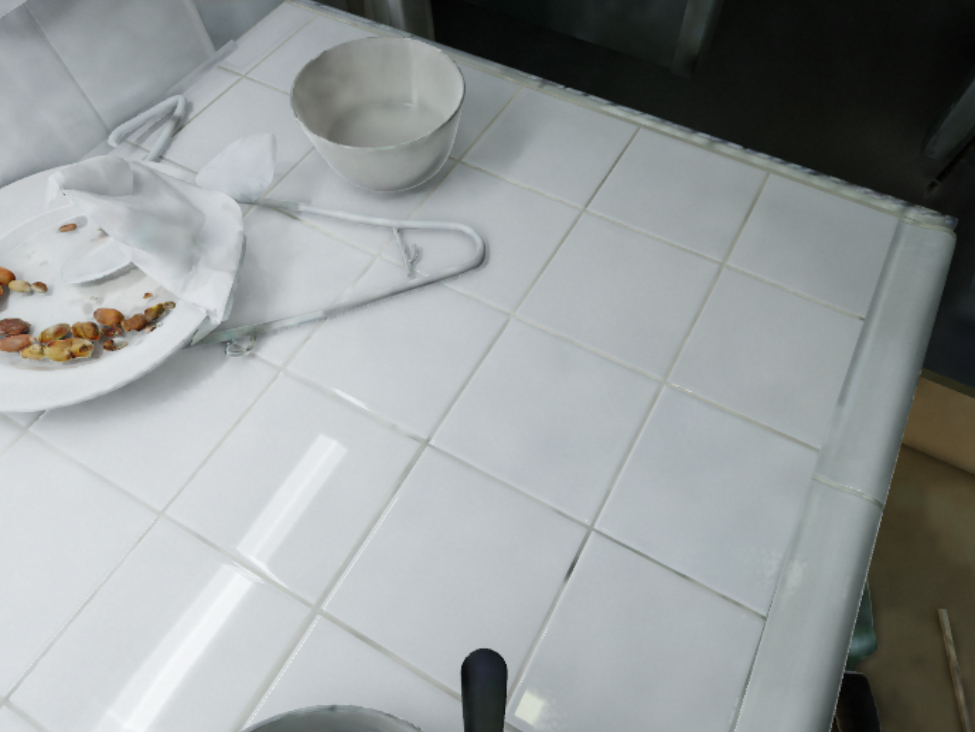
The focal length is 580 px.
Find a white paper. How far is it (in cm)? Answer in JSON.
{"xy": [198, 225], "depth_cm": 36.9}
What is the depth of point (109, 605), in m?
0.312
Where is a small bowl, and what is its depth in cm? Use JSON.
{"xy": [355, 108], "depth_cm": 46.8}
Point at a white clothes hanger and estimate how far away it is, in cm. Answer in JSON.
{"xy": [391, 224], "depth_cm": 42.8}
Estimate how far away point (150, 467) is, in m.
0.347
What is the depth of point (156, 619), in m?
0.309
